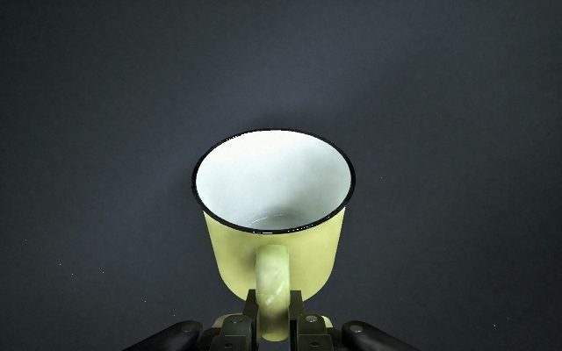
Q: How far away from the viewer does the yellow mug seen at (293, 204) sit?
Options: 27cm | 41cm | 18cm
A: 27cm
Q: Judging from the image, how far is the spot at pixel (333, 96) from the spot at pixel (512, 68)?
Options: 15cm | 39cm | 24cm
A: 15cm
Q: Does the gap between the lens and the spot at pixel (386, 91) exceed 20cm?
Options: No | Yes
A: Yes
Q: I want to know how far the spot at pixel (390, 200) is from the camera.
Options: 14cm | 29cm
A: 29cm
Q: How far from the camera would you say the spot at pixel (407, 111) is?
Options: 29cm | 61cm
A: 29cm
